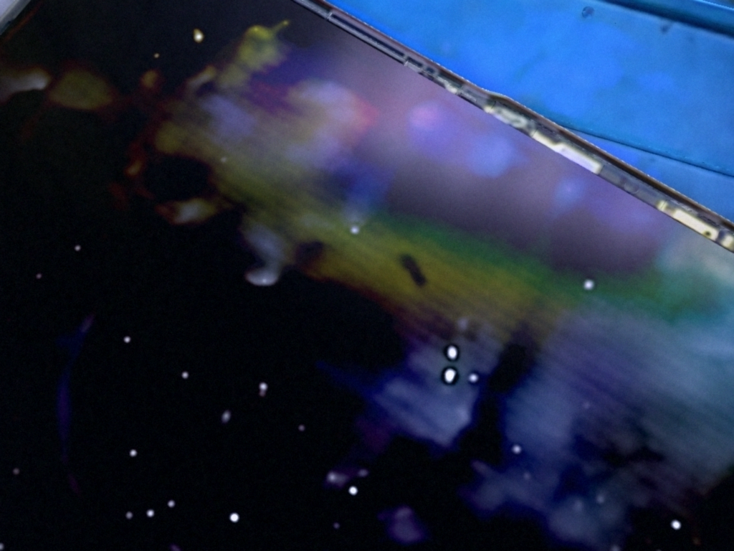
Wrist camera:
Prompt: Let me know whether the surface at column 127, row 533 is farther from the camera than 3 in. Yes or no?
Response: yes

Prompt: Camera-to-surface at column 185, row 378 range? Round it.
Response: 7 in

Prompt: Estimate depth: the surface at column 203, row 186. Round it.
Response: 8 in

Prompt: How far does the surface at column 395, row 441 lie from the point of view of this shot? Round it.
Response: 7 in

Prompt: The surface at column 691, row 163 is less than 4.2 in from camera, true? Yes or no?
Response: no

